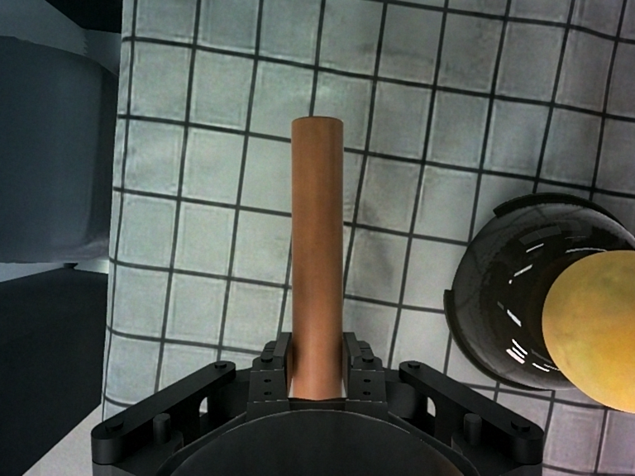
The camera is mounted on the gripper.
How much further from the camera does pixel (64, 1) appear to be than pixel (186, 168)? Approximately 237 mm
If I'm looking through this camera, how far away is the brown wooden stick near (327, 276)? Approximately 181 mm
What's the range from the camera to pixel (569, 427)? Approximately 260 mm
